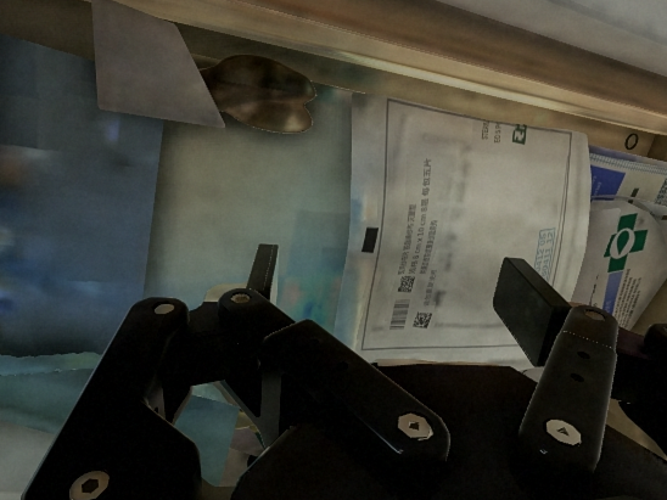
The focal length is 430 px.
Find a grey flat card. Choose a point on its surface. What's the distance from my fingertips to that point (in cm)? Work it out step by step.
Where the fingertips would meet: at (384, 261), depth ≈ 17.3 cm
Grey flat card: at (136, 67), depth ≈ 13.4 cm
Ahead = object depth - fingertip depth = 13.4 - 17.3 = -3.9 cm
Right of the fingertips ≈ -8.2 cm
Down from the fingertips ≈ -6.2 cm
Total distance = sqrt(ahead^2 + right^2 + down^2) = sqrt((-3.9)^2 + (-8.2)^2 + (-6.2)^2) = 11.0 cm
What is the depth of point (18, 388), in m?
0.141
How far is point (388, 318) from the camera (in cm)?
18.8
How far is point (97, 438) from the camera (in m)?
0.070
